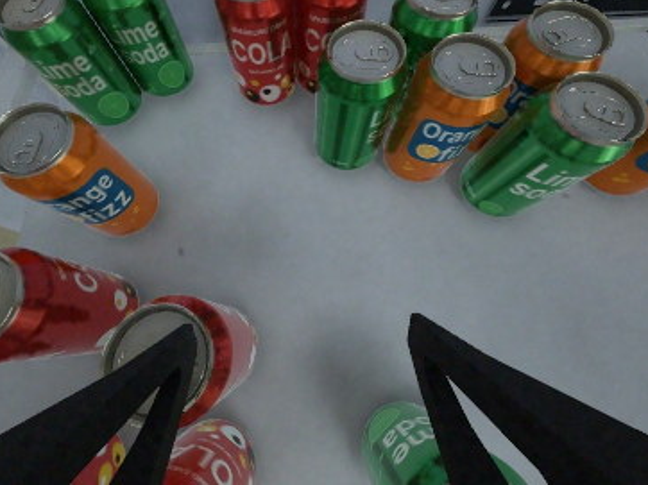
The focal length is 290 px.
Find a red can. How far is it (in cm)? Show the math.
Location: (74, 310)
Opposite edges: (16, 247), (29, 361)
Size in the image = sqrt((29 - 16)^2 + (361 - 247)^2) = 115 px
Real size: about 6.7 cm
Depth = focal length * real size / size in the image = 290 * 6.7 / 115 = 16.9 cm
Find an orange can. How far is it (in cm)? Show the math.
Location: (93, 187)
Opposite edges: (53, 209), (94, 127)
Size in the image = sqrt((94 - 53)^2 + (209 - 127)^2) = 92 px
Real size: about 6.4 cm
Depth = focal length * real size / size in the image = 290 * 6.4 / 92 = 20.2 cm
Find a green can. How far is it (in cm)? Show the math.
Location: (520, 169)
Opposite edges: (528, 100), (573, 184)
Size in the image = sqrt((573 - 528)^2 + (184 - 100)^2) = 95 px
Real size: about 6.6 cm
Depth = focal length * real size / size in the image = 290 * 6.6 / 95 = 20.1 cm
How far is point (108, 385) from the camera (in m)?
0.071
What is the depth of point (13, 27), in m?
0.218
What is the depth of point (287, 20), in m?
0.246
